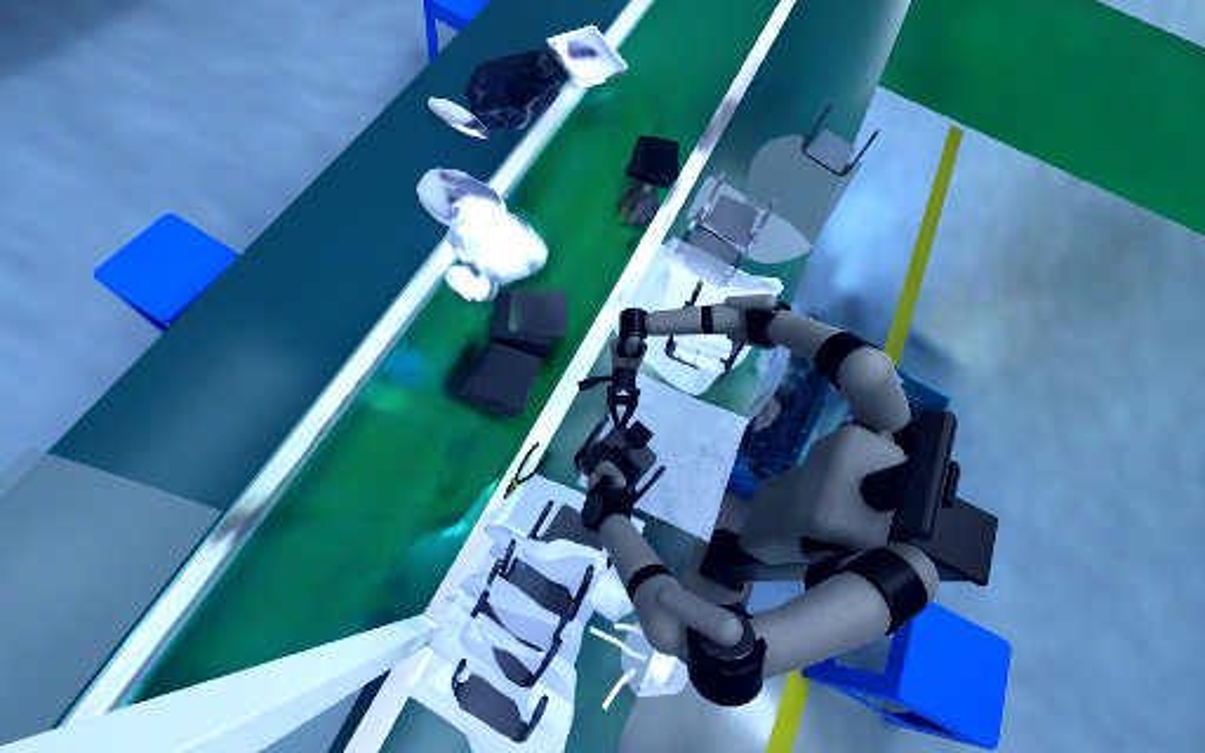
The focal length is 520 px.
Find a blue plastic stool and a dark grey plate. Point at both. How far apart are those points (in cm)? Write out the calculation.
Blue plastic stool: at (961, 697), depth ≈ 139.1 cm
Dark grey plate: at (504, 382), depth ≈ 124.6 cm
Offset in the image plane ≈ 147.1 cm
Depth offset = 139.1 - 124.6 = 14.5 cm
Straight-line distance = √(offset in the image plane² + depth offset²) = √(147.1² + 14.5²) = 147.8 cm
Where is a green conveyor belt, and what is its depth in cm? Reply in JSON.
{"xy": [297, 565], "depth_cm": 107.7}
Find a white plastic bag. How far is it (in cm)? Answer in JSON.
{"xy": [493, 241], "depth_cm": 134.9}
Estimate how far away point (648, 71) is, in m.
1.752
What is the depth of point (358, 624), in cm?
105.2
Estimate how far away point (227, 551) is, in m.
1.061
